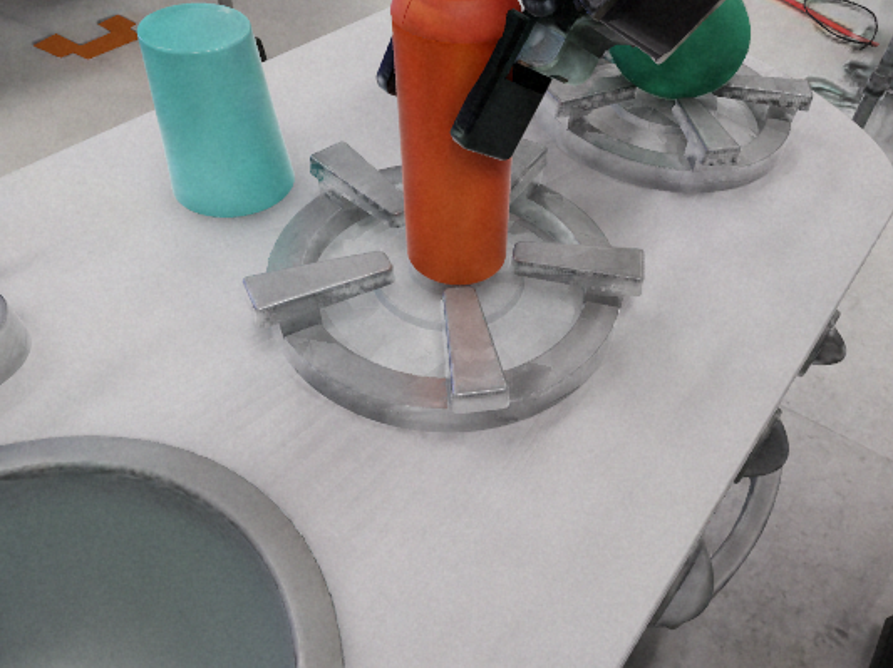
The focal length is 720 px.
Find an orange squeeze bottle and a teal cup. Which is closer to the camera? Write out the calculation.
Orange squeeze bottle: at (459, 200), depth: about 21.6 cm
Teal cup: at (211, 109), depth: about 25.7 cm
Compare the depths: 21.6 < 25.7
Closer: orange squeeze bottle
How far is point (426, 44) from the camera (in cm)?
18.2
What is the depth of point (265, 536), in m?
0.199
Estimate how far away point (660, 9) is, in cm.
16.5
